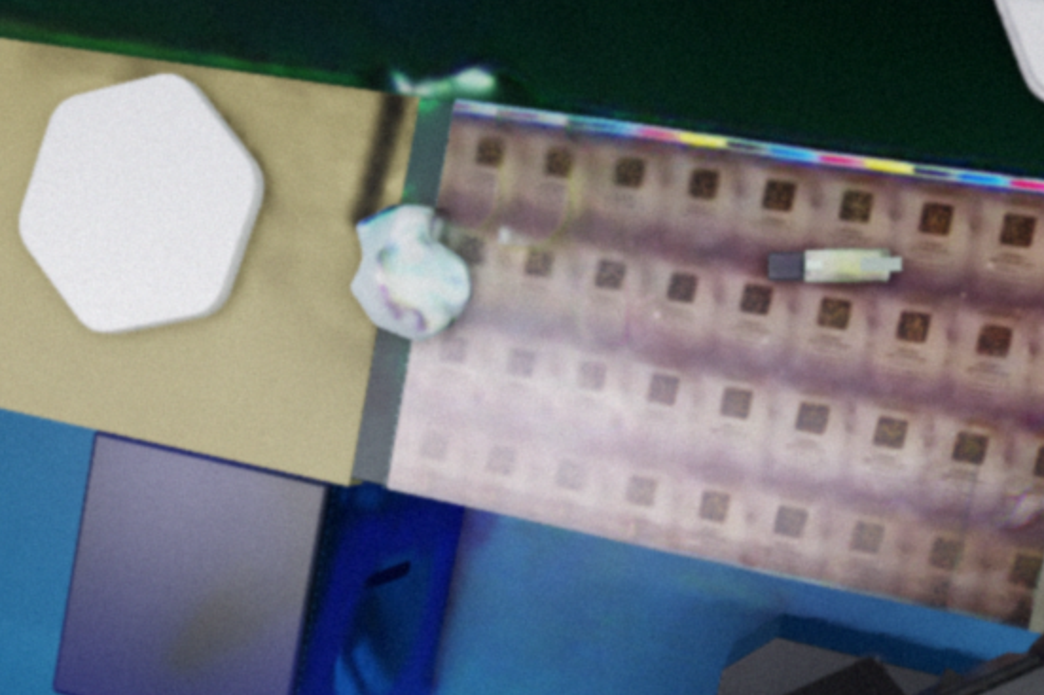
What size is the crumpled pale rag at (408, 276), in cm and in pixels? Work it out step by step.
Physical span ≈ 12.9 cm
Edge pixels: (375, 212), (438, 333)
Span in the image = √((438 - 375)² + (333 - 212)²) = 136 px
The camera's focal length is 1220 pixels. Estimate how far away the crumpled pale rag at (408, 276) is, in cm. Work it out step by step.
Distance from the camera = focal length · physical span / span in the image = 1220 · 12.9 / 136 = 115.7 cm
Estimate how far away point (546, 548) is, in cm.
194.7
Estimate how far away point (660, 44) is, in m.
1.105
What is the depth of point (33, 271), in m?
1.248
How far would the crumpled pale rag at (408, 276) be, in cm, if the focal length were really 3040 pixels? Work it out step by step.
Distance from the camera = focal length · physical span / span in the image = 3040 · 12.9 / 136 = 288.4 cm
